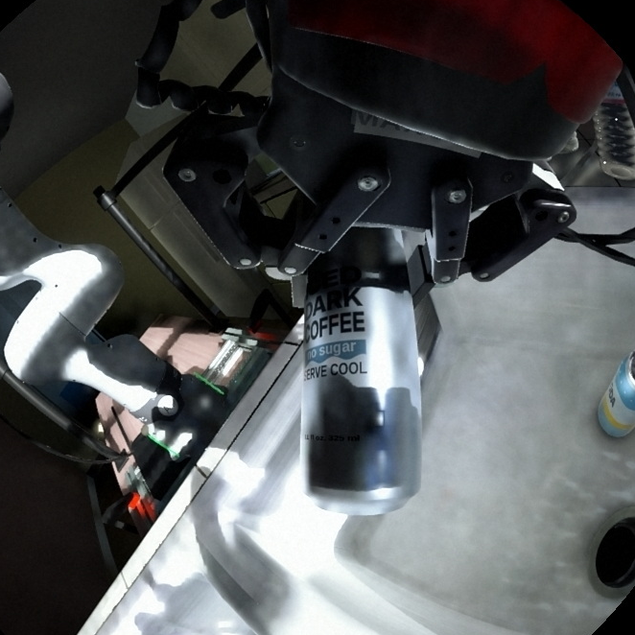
Q: What's the depth of the silver can at (368, 341) in this frame? Round it.
A: 0.11 metres
Q: For the log: distance between the silver can at (368, 341) and the blue drink can at (616, 410)? Round it.
A: 0.34 metres
Q: Distance of the surface at (232, 333) from the lens? Round it.
A: 0.73 metres
Q: Say the depth of the blue drink can at (616, 410). Round it.
A: 0.19 metres
Q: Need depth of the surface at (443, 324) from the camera. Round it.
A: 0.45 metres
Q: Which of the surface at (490, 485) and the surface at (196, 412) is at the greater distance from the camera?
A: The surface at (196, 412)
Q: Please tell me whether the surface at (317, 191) or the surface at (540, 552) is farther from the camera.
A: The surface at (540, 552)
